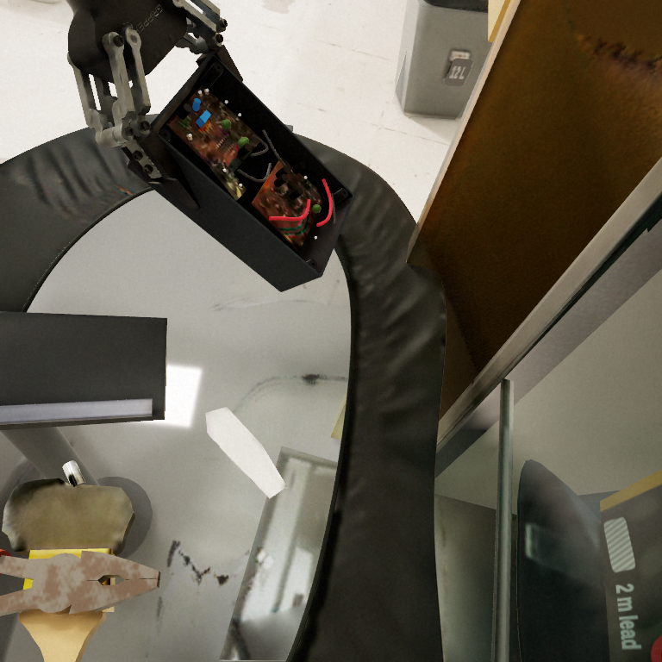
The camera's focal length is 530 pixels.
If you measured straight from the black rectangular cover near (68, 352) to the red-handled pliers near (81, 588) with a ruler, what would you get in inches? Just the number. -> 6.6
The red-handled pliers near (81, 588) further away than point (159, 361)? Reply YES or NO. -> NO
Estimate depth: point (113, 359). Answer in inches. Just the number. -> 15.5
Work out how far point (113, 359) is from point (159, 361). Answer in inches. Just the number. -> 1.3
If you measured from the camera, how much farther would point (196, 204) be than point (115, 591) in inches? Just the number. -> 2.2
